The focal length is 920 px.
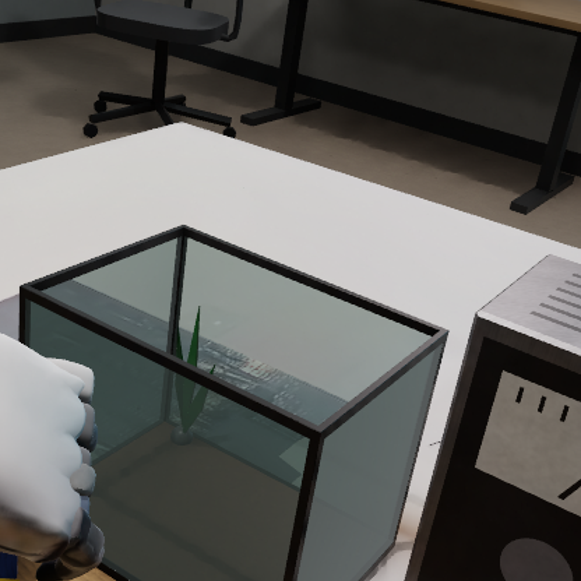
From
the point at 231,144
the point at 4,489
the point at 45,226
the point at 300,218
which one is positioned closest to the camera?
the point at 4,489

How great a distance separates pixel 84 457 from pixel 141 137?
0.979 meters

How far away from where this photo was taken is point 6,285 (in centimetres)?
84.1

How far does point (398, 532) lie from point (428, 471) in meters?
0.079

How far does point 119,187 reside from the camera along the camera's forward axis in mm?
1109

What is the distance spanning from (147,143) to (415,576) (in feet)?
3.040

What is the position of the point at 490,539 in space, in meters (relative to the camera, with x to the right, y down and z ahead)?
(0.094, 0.116, 0.431)

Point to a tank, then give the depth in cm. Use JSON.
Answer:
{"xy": [287, 394], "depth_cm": 60.1}

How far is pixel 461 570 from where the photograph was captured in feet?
1.463

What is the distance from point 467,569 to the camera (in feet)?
1.456

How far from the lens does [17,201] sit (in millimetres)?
1024

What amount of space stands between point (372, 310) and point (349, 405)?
0.118m

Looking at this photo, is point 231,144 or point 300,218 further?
point 231,144

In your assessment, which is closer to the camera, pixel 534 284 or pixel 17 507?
pixel 17 507

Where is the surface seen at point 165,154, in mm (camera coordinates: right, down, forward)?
(-169, -184, 1248)

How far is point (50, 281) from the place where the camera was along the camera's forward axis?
514 millimetres

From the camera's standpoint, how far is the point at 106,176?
1.138 m

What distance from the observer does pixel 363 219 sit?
1130 mm
